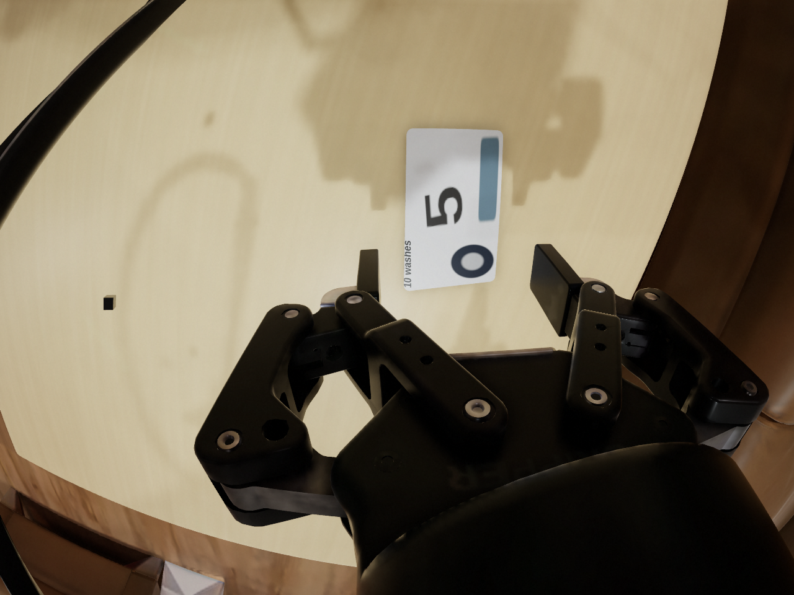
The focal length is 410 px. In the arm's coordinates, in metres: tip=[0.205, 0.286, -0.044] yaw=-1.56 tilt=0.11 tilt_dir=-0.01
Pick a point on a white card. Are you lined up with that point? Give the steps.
White card: at (453, 217)
Where the gripper would land: (441, 236)
Offset right in the picture ≈ 0.006 m
Offset up in the picture ≈ 0.009 m
Picture right, in the arm's axes = (cos(yaw), sin(yaw)) = (cos(-1.56), sin(-1.56)) = (0.011, -1.000)
Picture up, in the arm's axes = (-sin(yaw), cos(yaw)) = (1.000, 0.011)
Move = offset right × picture right + offset up × picture up = 0.006 × (0.011, -1.000) + 0.009 × (1.000, 0.011) = (0.009, -0.006) m
New position = tip + move = (0.205, 0.286) + (0.009, -0.006) = (0.214, 0.280) m
Distance to move = √(0.009² + (-0.006)²) = 0.011 m
Lined up (within 0.02 m)? 0.011 < 0.02, so yes
